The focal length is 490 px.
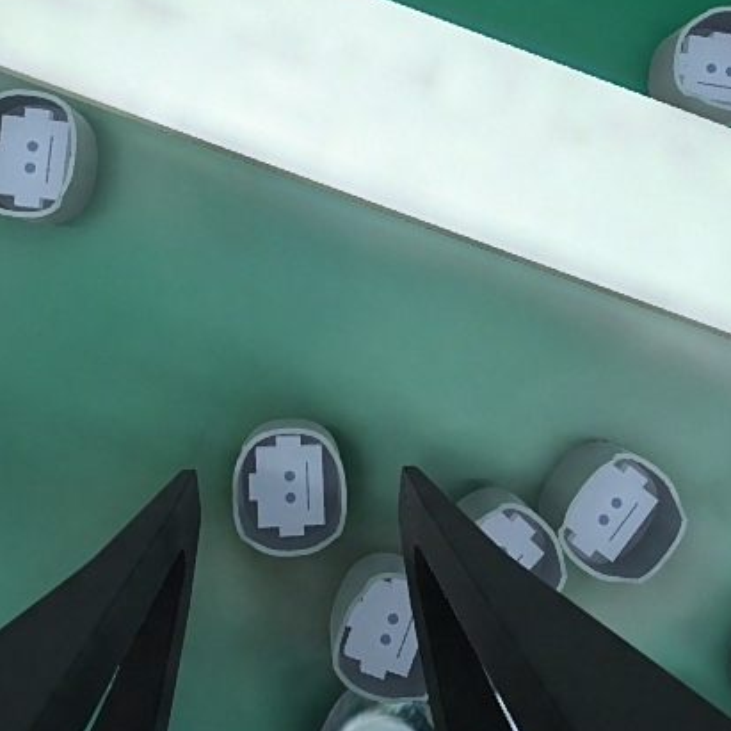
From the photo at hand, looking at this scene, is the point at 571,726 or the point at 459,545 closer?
the point at 571,726

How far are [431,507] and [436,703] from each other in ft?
0.103

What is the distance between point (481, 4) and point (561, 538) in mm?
134

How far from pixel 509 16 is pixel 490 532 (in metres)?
0.131

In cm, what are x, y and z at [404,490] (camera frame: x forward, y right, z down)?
(10.8, 0.7, 2.4)

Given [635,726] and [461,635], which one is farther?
[461,635]

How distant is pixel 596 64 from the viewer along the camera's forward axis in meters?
0.129

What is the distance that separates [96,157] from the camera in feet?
0.350

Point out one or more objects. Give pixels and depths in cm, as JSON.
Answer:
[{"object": "grey housing", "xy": [22, 152], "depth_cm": 9.9}]

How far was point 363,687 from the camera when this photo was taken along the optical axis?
125 mm

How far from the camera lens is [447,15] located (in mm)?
121

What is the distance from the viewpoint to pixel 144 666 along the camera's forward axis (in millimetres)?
86

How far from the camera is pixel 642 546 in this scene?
133 millimetres

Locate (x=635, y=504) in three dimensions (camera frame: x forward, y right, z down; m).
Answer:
(0.131, 0.062, 0.031)

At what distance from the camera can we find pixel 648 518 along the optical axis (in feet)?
0.440

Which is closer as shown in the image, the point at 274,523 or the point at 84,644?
the point at 84,644

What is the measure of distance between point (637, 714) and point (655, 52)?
0.479ft

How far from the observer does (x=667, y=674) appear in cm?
5.8
